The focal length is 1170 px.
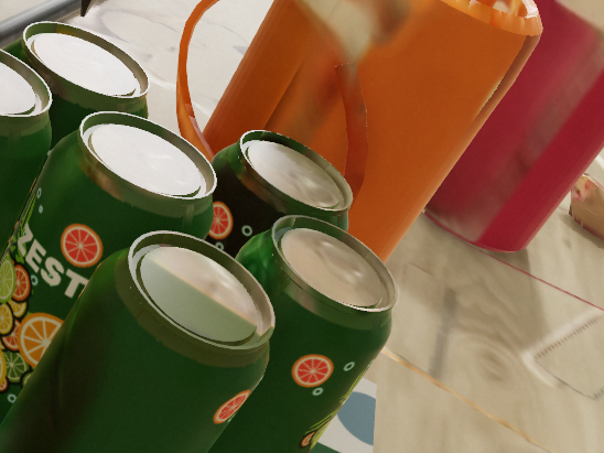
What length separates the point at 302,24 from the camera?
1.793ft

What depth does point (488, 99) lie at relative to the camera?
21.98 inches

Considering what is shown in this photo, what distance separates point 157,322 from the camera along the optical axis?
361 mm

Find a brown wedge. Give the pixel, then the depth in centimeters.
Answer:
(595, 198), 107.1 centimeters

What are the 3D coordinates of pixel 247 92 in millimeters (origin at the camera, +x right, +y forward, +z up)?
(-27, 574, 66)

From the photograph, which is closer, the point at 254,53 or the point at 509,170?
the point at 254,53

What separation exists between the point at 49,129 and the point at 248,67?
17.3cm

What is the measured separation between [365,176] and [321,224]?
0.107m

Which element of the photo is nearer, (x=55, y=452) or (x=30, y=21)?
(x=55, y=452)

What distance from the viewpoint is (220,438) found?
0.439 meters

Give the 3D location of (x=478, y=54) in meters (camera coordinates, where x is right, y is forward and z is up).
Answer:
(0.081, 0.532, 0.079)

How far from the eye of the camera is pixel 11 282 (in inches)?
17.09

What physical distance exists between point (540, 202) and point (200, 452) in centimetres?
57.5

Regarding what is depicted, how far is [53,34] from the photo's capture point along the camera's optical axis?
47.8 cm

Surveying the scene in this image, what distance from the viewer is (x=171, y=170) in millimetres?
434

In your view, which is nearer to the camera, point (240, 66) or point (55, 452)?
point (55, 452)

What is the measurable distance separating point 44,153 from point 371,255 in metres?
0.131

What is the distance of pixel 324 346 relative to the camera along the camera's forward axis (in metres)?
0.416
